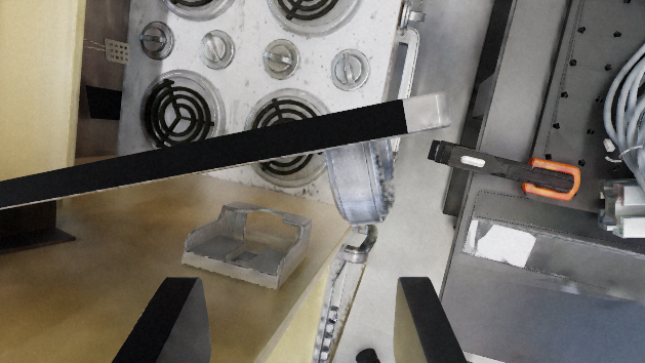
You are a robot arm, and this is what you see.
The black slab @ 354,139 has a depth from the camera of 3.9 inches.
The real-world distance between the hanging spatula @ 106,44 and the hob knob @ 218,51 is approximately 5.3 inches.
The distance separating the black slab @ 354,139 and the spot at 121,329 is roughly 6.0 inches.
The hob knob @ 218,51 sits 20.6 inches from the camera.
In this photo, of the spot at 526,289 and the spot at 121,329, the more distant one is the spot at 526,289.
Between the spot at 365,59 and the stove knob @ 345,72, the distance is 1.2 inches.
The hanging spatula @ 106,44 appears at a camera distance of 18.2 inches.
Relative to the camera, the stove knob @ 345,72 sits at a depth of 19.2 inches.
